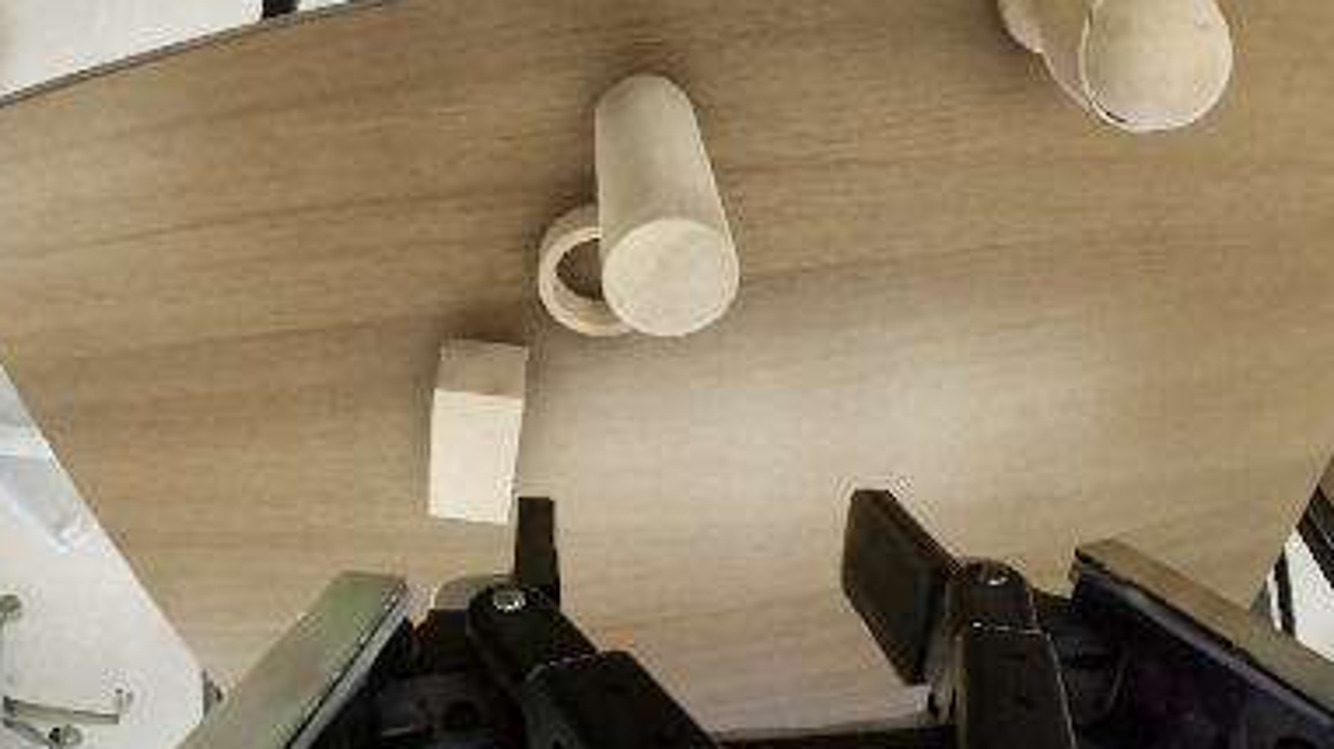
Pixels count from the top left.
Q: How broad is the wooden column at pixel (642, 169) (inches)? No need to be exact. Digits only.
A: 1
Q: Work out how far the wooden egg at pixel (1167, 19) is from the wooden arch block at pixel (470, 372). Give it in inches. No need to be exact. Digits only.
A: 9
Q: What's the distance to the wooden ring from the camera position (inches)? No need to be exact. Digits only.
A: 11
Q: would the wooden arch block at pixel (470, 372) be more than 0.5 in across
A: Yes
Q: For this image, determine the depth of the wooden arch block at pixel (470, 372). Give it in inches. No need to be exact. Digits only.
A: 11
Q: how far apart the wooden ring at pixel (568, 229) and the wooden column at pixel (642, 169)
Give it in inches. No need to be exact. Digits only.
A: 3
